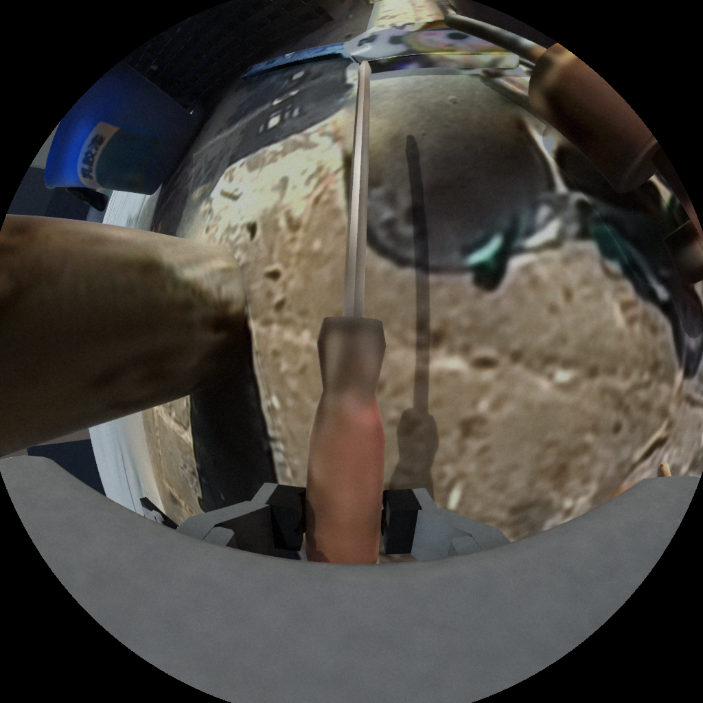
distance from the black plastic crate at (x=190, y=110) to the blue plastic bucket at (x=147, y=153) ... 25.4 cm
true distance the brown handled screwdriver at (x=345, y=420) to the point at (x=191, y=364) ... 12.1 cm
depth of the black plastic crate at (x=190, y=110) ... 33.1 cm
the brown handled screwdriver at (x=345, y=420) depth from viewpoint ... 6.8 cm
